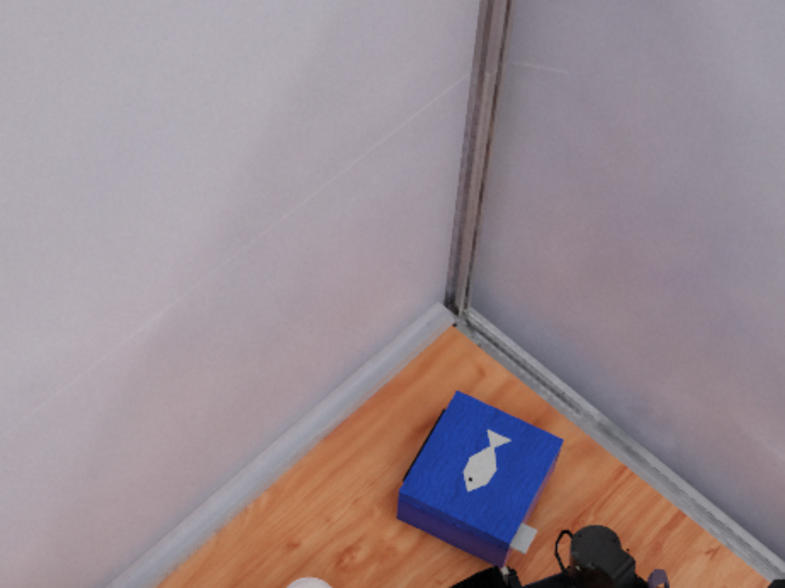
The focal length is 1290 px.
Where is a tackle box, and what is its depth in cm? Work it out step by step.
Location: (468, 505)
Edges: (450, 545), (512, 416)
Size in pixels = √((512 − 450)² + (545 − 416)²) = 143 px
True size ≈ 18.7 cm
Depth = focal length × true size / size in pixels = 1290 × 18.7 / 143 = 168.7 cm
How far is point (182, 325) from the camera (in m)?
1.353
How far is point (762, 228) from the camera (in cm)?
135.5
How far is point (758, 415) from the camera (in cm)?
158.2
